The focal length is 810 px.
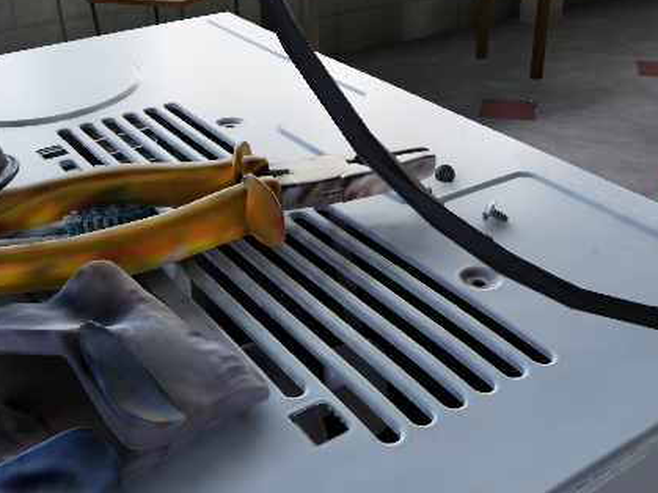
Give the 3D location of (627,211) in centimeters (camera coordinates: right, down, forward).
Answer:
(11.9, -1.4, 33.1)

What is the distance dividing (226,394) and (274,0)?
0.344ft

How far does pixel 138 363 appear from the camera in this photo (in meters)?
0.21

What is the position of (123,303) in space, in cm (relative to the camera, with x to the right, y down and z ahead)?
(-6.2, 1.7, 24.3)

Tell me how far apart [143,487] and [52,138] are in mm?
240

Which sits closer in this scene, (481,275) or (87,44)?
(481,275)

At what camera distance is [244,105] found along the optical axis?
43.2cm

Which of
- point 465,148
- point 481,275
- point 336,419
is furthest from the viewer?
point 336,419

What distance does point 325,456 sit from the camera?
21.4 centimetres

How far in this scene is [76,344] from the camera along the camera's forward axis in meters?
0.21

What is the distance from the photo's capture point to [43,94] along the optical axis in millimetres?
442

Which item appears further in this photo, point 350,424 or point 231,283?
point 231,283

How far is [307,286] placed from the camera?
22.11 inches

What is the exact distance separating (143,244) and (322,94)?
0.400 ft

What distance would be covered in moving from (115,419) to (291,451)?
4.7 centimetres

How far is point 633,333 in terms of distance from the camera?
262 millimetres

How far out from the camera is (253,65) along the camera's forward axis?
491mm

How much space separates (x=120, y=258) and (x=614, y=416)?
0.541 ft

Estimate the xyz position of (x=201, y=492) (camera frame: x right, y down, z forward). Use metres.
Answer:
(-0.032, 0.062, 0.202)

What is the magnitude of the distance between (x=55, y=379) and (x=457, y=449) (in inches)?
4.52

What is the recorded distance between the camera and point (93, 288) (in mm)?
245

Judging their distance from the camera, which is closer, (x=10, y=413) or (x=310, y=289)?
(x=10, y=413)

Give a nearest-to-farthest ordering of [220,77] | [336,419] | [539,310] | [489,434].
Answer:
[489,434], [539,310], [220,77], [336,419]
